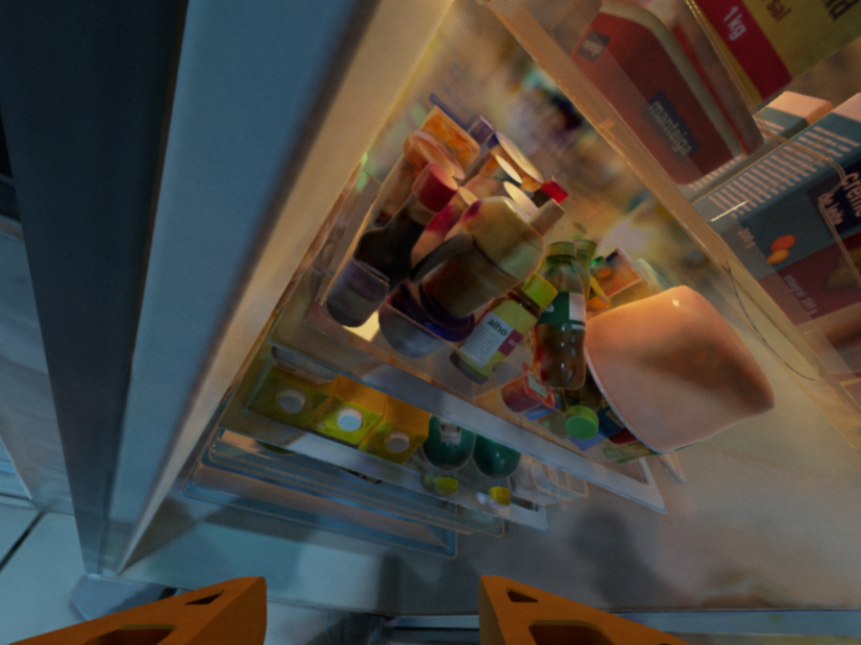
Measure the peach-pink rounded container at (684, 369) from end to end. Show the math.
True span ~ 14.0 cm
Opposite edges: (649, 297), (707, 437)
Apparent span = sqrt((707 - 649)**2 + (437 - 297)**2) = 152 px
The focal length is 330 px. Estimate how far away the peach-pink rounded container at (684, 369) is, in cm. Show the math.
Depth = focal length * true span / apparent span = 330 * 14.0 / 152 = 30.4 cm
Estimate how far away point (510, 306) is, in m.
0.315
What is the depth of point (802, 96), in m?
0.226
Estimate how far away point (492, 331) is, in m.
0.319
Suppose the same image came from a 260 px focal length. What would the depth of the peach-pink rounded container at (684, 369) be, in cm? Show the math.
Depth = focal length * true span / apparent span = 260 * 14.0 / 152 = 23.9 cm
